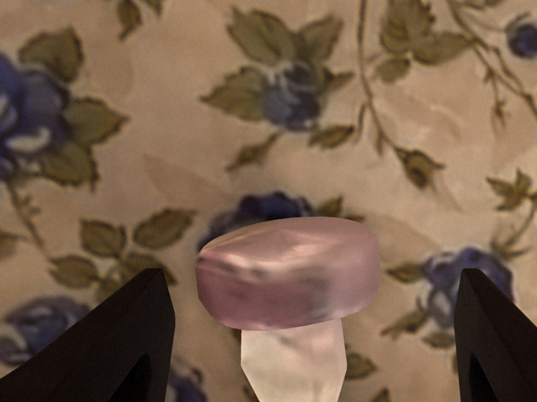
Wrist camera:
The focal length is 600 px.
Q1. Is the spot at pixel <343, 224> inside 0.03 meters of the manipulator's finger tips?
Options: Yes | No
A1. Yes

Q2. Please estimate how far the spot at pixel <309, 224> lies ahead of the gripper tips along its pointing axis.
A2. 16 millimeters

